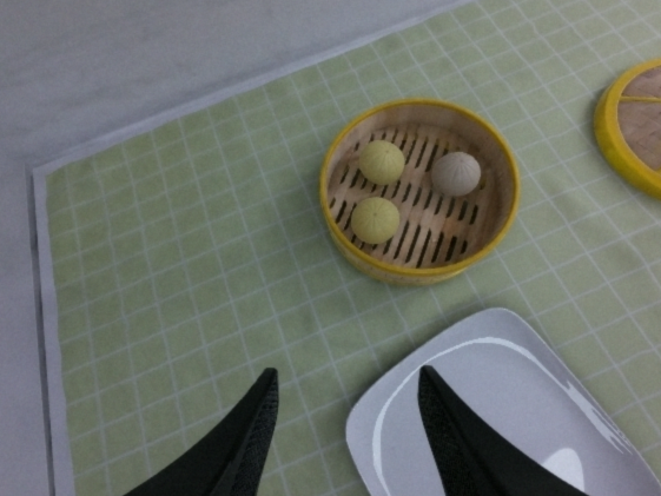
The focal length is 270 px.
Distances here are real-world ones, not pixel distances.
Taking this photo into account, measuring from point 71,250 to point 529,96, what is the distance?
692 millimetres

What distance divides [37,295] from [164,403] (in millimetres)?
252

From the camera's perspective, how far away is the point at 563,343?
0.287m

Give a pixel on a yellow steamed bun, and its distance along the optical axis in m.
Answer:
(374, 223), 0.293 m

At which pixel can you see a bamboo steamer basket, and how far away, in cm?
(500, 194), 31.6 cm

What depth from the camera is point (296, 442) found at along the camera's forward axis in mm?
297

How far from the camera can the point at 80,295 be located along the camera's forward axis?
384mm

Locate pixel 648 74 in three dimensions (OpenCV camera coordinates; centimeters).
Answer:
(42.6, -23.1, 34.3)

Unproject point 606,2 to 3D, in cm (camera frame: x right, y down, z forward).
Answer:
(43.3, -38.3, 40.8)

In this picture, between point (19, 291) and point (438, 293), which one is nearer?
point (438, 293)

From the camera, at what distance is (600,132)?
1.118ft

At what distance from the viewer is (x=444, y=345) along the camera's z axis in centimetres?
29.5

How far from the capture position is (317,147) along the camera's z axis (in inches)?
15.81

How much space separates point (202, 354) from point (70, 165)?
372mm

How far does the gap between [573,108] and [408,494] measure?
1.724 feet

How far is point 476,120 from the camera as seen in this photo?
1.013ft

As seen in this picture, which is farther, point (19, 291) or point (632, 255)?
point (19, 291)

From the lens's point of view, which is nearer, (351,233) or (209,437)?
(209,437)

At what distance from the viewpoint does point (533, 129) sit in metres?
0.365
